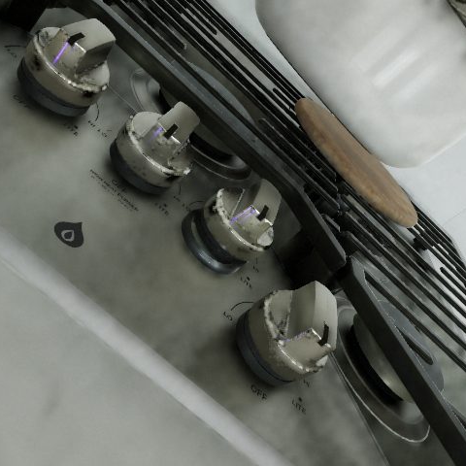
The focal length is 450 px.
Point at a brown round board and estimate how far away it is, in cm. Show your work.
Pixel: (385, 194)
Edges: (295, 103), (415, 224)
Span in pixels = √((415 - 295)² + (224 - 103)²) = 170 px
Physical span ≈ 17.2 cm
Depth = focal length × physical span / span in pixels = 450 × 17.2 / 170 = 45.5 cm
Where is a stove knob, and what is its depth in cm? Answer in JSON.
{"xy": [70, 65], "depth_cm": 21.4}
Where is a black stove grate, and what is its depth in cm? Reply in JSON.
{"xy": [313, 231], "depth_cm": 29.0}
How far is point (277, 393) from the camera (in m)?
0.210
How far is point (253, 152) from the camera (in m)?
0.297
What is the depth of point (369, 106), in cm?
28.2
